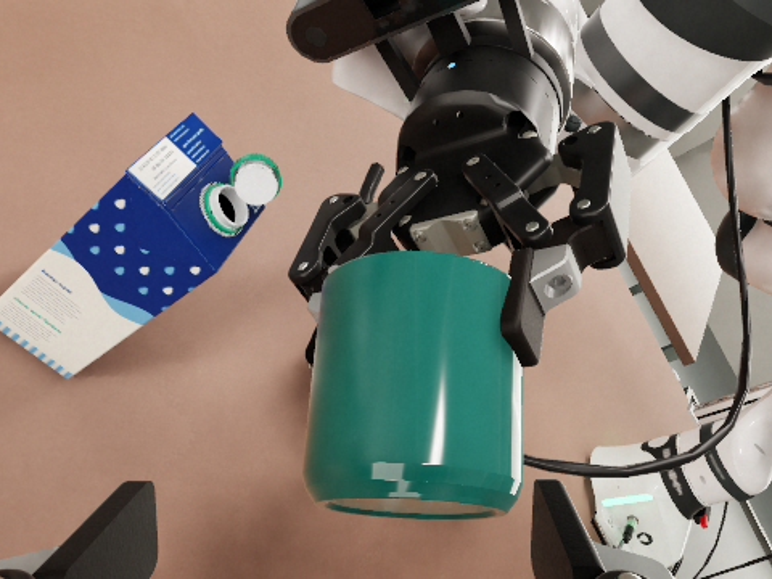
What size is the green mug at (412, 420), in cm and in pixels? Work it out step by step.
Actual size ≈ 9.2 cm
Opposite edges: (411, 519), (416, 251)
Size in the image = √((416 − 411)² + (519 − 251)²) = 268 px
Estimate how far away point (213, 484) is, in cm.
52.2
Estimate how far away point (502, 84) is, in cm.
28.5
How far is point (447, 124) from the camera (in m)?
0.288
